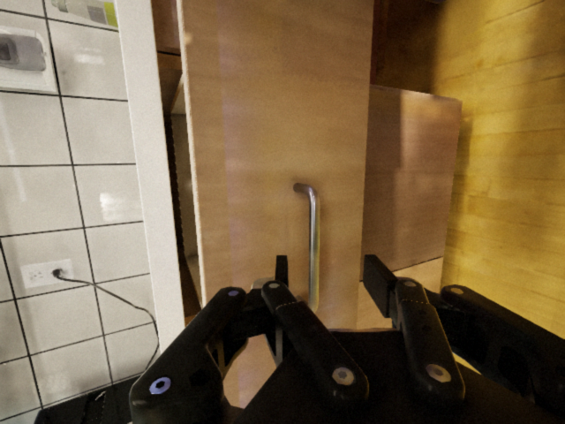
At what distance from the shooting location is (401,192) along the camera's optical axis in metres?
0.613

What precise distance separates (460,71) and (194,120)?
0.891 meters

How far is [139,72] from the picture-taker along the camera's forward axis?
31.0 centimetres

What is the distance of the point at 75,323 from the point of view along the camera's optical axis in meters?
0.861

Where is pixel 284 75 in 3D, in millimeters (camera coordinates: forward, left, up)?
(184, -2, 100)

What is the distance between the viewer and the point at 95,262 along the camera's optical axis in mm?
857

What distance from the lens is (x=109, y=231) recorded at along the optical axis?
85.9 cm

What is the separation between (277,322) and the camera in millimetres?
98

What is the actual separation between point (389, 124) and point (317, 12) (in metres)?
0.429

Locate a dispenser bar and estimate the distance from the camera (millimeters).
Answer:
(30, 55), 621 millimeters

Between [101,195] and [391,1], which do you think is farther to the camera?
[391,1]

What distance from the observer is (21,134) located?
719 mm

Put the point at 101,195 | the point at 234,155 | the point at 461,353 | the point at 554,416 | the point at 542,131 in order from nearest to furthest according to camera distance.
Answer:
the point at 554,416 < the point at 461,353 < the point at 234,155 < the point at 542,131 < the point at 101,195

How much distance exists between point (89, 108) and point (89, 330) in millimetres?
753

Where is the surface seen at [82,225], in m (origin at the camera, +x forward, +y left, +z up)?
(0.822, 0.656, -0.045)

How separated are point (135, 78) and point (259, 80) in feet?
0.737

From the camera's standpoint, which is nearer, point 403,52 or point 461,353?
point 461,353

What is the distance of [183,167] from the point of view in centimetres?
61.3
